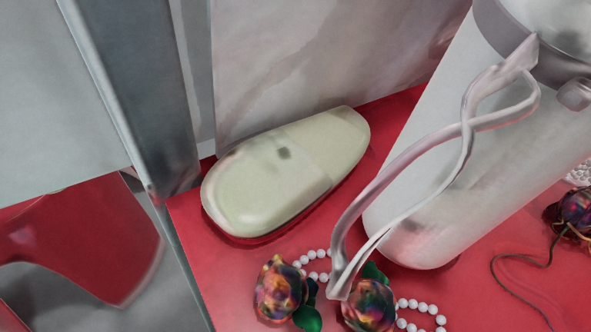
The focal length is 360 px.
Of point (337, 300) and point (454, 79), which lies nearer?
point (454, 79)

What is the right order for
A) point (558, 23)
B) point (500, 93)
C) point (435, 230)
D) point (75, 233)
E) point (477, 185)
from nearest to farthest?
point (558, 23) < point (500, 93) < point (477, 185) < point (435, 230) < point (75, 233)

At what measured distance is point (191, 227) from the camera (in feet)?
0.914

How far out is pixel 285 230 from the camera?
0.287 metres

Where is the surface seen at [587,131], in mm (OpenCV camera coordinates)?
(113, -13, 141)

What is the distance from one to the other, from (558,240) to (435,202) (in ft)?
0.600

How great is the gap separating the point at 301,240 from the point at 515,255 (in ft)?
0.565

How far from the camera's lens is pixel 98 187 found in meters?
0.683

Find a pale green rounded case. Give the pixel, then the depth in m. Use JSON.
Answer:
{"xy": [289, 180], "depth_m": 0.277}

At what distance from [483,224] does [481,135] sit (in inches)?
2.80

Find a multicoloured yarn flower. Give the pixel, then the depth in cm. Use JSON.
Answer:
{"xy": [285, 293], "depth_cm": 23.3}

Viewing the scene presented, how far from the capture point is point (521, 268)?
0.958 ft

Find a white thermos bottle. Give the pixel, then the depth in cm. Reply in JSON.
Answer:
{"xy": [471, 147], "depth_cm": 12.1}

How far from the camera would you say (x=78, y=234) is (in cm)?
66.5

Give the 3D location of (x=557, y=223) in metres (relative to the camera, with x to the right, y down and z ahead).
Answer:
(0.217, 0.047, 0.302)

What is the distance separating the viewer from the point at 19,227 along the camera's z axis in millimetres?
567

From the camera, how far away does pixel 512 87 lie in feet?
0.463

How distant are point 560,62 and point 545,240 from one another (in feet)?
0.796

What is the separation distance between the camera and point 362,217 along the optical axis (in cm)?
30.1

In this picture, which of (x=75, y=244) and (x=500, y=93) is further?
(x=75, y=244)
